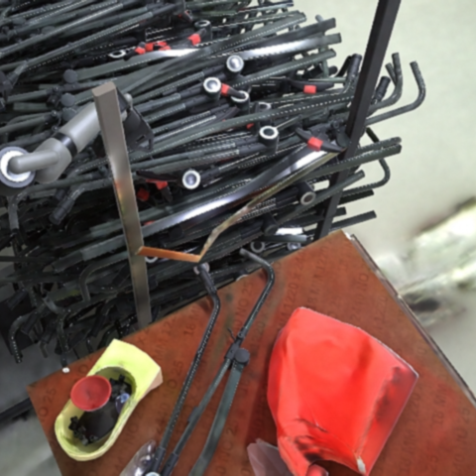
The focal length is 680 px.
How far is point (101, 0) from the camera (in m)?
2.167
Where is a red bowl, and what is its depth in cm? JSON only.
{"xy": [92, 397], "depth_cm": 168.6}
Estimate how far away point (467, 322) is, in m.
2.434
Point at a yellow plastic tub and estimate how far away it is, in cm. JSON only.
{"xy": [141, 368], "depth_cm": 170.5}
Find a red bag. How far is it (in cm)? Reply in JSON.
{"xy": [334, 379], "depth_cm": 165.2}
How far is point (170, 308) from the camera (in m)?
2.535
